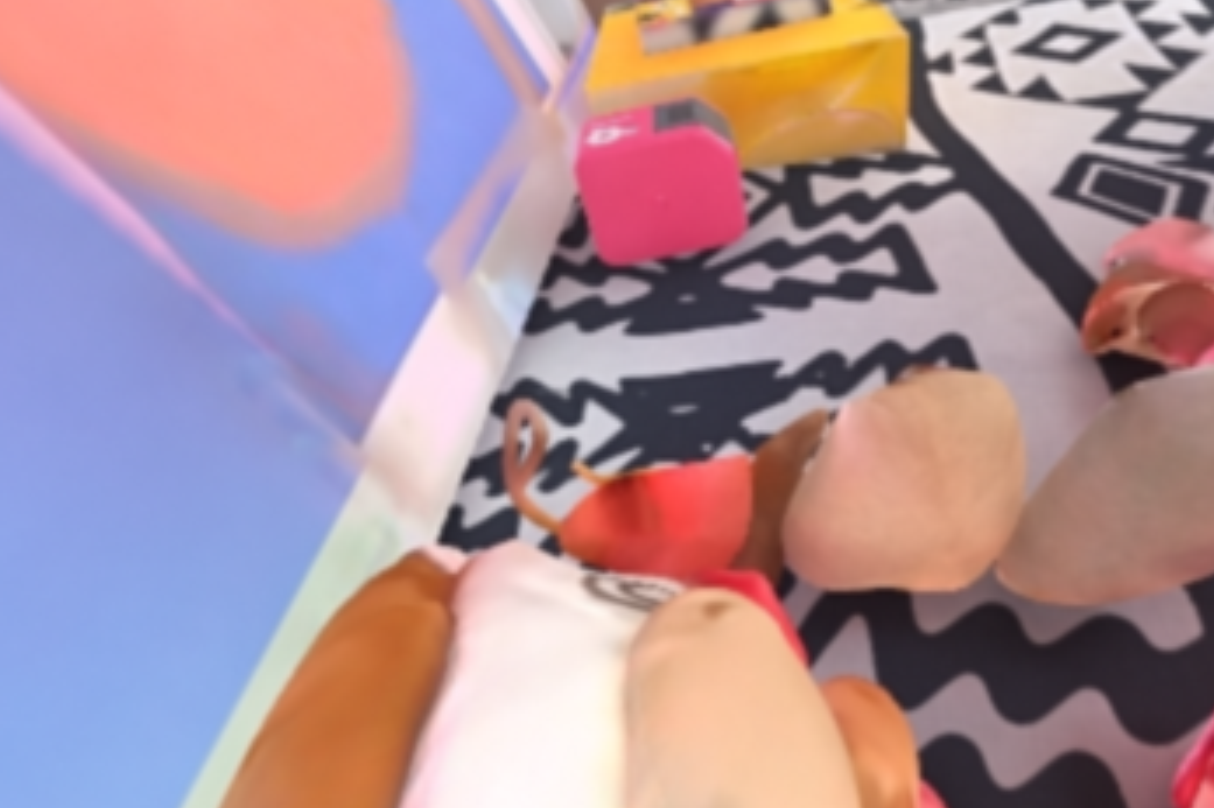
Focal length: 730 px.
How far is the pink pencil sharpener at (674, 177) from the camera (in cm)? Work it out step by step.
Actual size ≈ 7.6 cm
Edge pixels: (581, 199), (737, 163)
Size in pixels = sqrt((737 - 581)^2 + (199 - 163)^2) = 160 px
Depth = focal length * actual size / size in pixels = 730 * 7.6 / 160 = 34.7 cm
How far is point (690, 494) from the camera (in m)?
0.177
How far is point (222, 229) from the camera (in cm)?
20.9
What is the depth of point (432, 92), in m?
0.329
